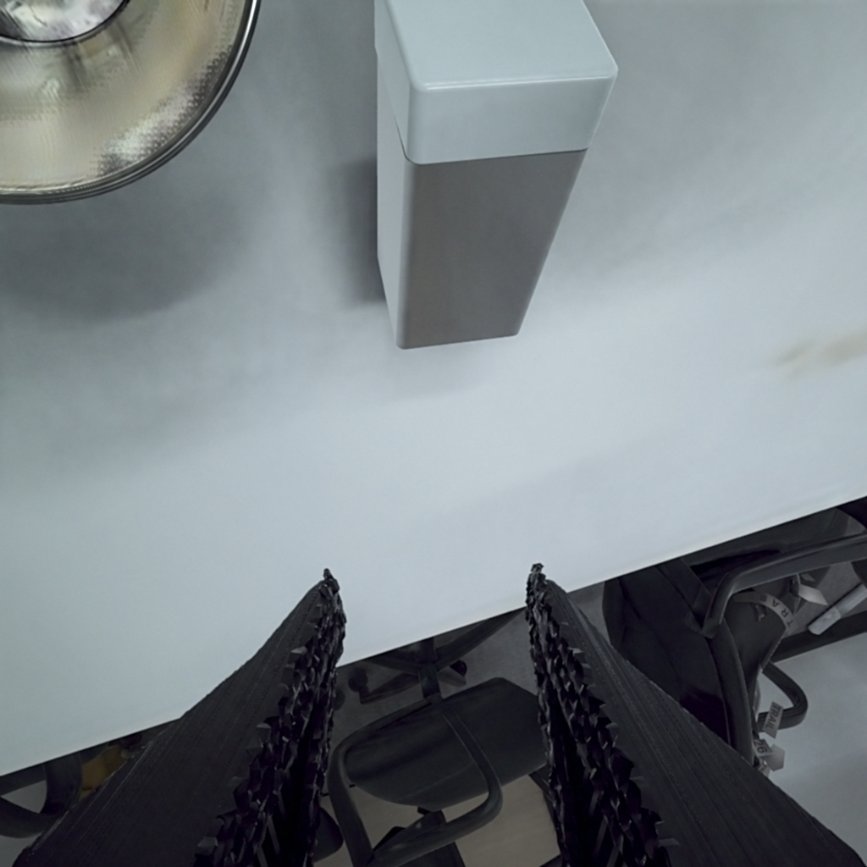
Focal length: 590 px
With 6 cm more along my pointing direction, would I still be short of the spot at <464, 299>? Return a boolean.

true

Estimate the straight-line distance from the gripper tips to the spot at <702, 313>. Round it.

approximately 29 cm

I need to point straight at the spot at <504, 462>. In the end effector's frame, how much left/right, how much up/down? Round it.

5 cm right, then 12 cm down

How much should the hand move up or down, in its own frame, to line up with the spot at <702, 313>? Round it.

2 cm down

